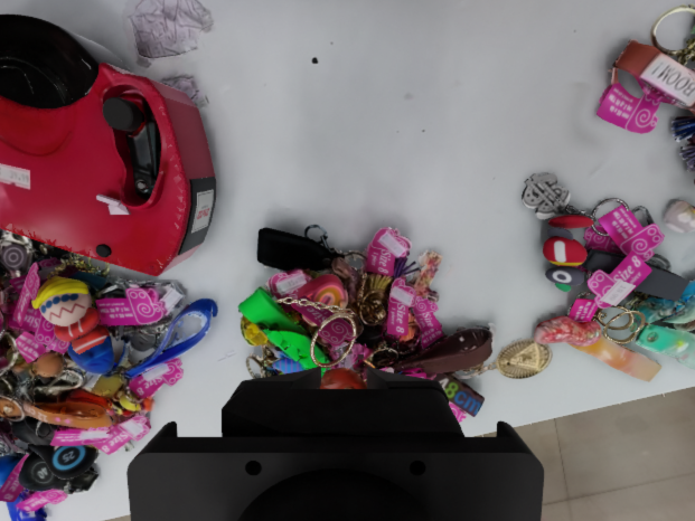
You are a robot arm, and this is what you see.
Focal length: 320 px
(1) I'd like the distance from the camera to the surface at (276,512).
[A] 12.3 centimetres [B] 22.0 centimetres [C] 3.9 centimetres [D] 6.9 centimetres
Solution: D
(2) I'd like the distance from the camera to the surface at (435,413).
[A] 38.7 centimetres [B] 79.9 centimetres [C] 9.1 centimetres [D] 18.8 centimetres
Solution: C
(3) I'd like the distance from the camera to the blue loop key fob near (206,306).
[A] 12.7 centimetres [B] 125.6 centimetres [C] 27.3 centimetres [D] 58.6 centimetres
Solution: C
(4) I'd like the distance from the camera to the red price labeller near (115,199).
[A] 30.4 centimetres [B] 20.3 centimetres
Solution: B
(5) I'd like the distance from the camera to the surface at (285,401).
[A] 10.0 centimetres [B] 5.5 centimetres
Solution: A
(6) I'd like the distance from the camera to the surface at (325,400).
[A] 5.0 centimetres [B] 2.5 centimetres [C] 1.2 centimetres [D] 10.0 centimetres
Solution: D
